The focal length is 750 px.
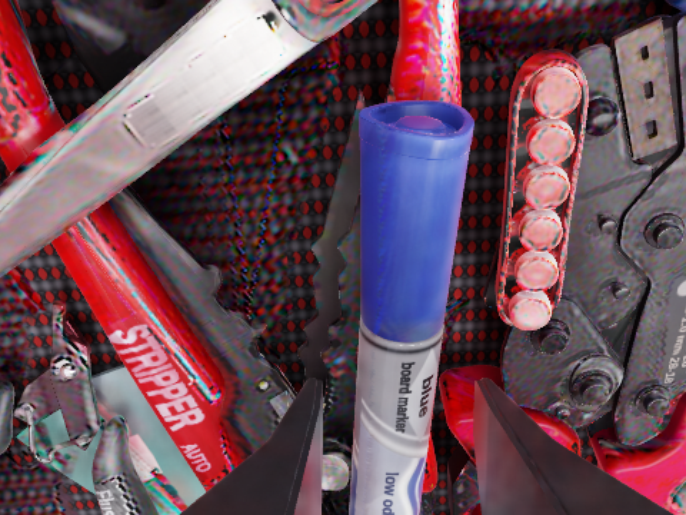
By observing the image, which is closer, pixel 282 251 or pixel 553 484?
pixel 553 484

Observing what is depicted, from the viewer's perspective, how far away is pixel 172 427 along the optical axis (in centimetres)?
15.5

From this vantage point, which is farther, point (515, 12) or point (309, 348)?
point (309, 348)

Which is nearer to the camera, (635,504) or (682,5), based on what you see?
(635,504)

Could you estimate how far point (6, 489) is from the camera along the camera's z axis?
19.4 centimetres

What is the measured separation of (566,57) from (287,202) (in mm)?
62

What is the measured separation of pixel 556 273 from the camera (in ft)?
0.443

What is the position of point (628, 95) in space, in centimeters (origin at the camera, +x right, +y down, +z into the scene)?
(4.9, -2.8, 12.9)

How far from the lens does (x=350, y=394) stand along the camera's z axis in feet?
0.523

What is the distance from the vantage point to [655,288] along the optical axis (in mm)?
149

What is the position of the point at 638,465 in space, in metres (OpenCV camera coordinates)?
(0.066, 0.046, 0.166)

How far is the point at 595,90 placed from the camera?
128 millimetres

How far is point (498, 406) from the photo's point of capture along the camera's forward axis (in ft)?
0.409

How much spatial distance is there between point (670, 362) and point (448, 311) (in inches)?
1.89

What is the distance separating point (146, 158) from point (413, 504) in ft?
0.282

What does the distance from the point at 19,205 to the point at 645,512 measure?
10.4 cm

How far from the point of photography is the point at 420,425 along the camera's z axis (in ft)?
0.459
